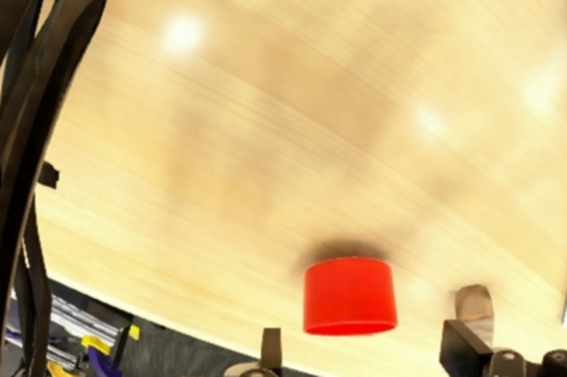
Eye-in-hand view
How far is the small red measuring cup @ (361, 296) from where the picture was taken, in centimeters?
The small red measuring cup @ (361, 296) appears at a camera distance of 18.9 centimeters.
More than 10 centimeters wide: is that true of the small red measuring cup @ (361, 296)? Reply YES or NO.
NO
